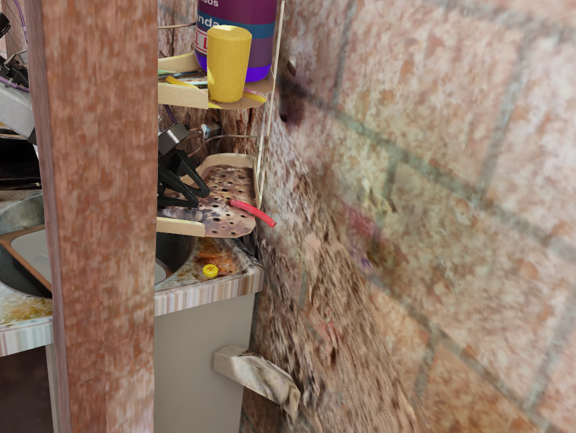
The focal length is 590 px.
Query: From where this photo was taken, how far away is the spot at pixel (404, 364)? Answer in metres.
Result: 0.862
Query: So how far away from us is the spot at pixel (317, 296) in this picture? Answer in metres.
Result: 1.028
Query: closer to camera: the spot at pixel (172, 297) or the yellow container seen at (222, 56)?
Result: yellow container seen at (222, 56)
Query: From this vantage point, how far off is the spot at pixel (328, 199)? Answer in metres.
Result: 0.950
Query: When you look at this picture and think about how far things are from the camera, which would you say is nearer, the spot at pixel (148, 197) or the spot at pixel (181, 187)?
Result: spot at pixel (148, 197)
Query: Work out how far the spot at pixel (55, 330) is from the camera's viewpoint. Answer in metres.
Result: 0.923
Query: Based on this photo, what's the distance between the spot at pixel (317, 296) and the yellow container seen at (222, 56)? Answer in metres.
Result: 0.450
